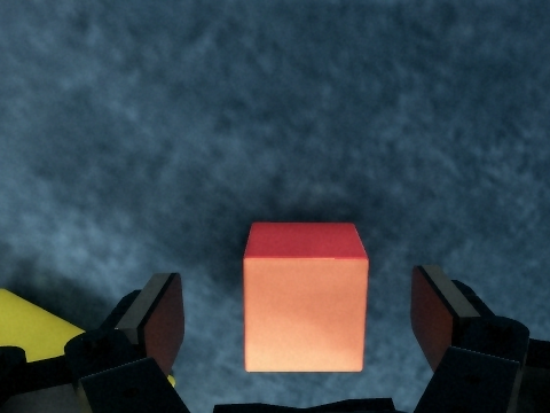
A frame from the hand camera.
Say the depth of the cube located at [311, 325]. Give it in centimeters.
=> It's roughly 14.8 cm from the lens.
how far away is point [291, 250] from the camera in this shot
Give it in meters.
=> Estimated at 0.148 m.
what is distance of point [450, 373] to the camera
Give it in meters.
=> Roughly 0.080 m.
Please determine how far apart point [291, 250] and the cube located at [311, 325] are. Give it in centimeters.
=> Roughly 2.3 cm.
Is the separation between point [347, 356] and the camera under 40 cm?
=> yes
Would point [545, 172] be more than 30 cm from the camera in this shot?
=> no
